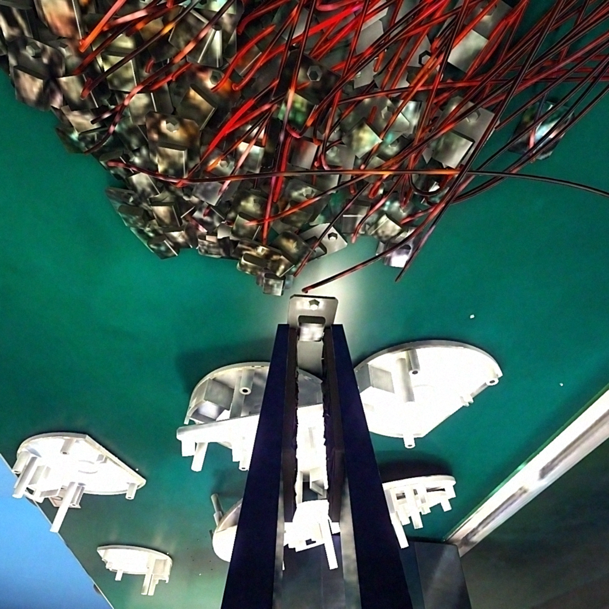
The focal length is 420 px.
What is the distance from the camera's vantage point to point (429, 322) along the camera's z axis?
190 millimetres

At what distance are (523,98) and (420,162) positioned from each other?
0.109 ft

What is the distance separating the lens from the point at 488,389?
22.5 centimetres

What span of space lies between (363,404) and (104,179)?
15.3cm

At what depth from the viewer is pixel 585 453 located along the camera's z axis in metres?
0.273

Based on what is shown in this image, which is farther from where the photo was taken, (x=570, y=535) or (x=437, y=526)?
(x=570, y=535)

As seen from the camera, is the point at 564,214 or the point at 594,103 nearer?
the point at 594,103

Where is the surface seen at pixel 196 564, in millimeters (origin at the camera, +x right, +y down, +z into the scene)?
(-115, 278, 444)

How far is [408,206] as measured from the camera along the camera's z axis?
5.48 inches

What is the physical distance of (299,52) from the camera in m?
0.098

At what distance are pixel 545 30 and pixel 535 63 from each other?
19 millimetres

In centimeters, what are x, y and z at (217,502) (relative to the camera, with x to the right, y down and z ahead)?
(-6.5, 14.7, 31.0)

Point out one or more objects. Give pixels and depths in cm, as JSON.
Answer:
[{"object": "small wired component", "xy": [520, 77], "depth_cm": 7.8}]

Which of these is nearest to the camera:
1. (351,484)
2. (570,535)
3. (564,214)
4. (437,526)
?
(351,484)

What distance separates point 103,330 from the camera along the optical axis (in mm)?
195

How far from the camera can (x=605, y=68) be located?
106 millimetres

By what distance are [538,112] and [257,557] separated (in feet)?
0.440

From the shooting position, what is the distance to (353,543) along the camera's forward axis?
0.072 m
